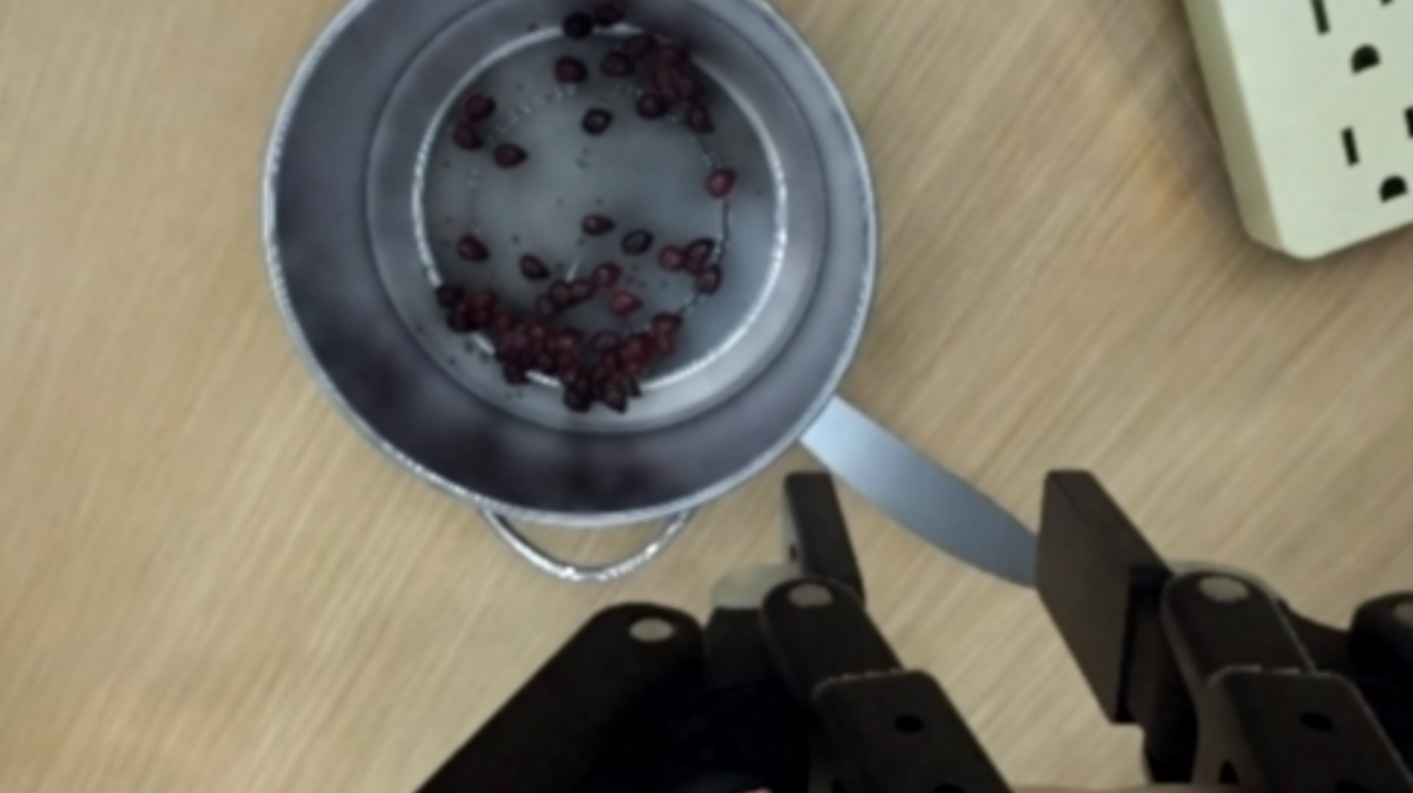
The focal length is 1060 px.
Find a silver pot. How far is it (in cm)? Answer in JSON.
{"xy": [351, 168], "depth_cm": 24.3}
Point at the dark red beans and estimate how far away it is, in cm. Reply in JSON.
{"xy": [609, 386], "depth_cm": 26.9}
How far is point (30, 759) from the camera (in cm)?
33.7
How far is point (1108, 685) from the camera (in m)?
0.14
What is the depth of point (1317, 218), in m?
0.23
